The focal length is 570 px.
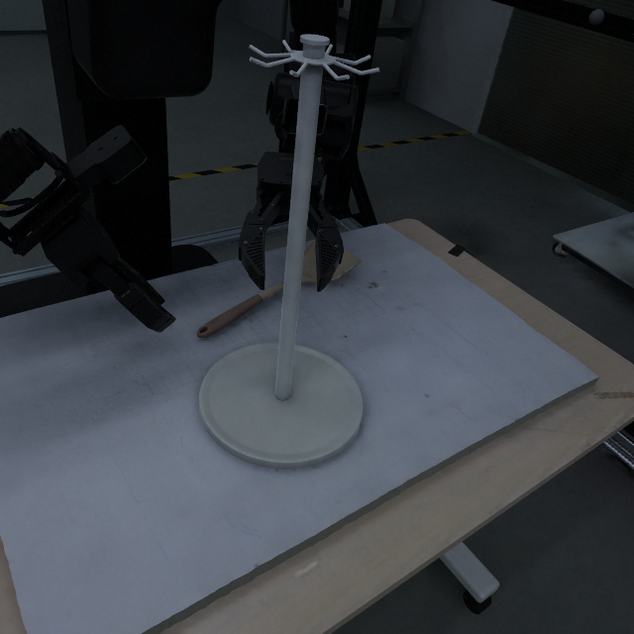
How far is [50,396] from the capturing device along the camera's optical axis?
2.271 ft

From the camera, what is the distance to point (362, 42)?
6.708 feet

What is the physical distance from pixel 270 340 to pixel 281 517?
0.29m

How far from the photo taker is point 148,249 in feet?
3.87

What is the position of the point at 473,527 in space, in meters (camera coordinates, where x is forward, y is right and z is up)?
(0.642, 0.177, -0.239)

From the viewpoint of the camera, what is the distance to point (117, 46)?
759 millimetres

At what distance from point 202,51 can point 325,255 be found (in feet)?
1.33

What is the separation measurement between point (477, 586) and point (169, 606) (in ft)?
2.73

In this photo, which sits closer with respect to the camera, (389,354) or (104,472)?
(104,472)

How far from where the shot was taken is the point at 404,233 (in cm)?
117.6

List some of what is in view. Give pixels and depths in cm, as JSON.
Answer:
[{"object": "white utensil stand", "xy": [311, 406], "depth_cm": 71.4}, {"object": "beige spatula", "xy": [256, 299], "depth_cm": 86.5}]

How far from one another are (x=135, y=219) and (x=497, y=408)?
77.0cm

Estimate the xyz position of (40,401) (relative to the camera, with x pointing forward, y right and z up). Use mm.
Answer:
(684, -335, -102)

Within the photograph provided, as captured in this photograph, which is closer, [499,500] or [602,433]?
[499,500]

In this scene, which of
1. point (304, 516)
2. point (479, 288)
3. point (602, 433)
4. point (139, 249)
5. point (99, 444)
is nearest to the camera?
point (304, 516)

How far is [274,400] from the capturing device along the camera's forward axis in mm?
714

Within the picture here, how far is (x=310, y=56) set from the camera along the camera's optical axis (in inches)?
18.62

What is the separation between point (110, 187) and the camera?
41.53 inches
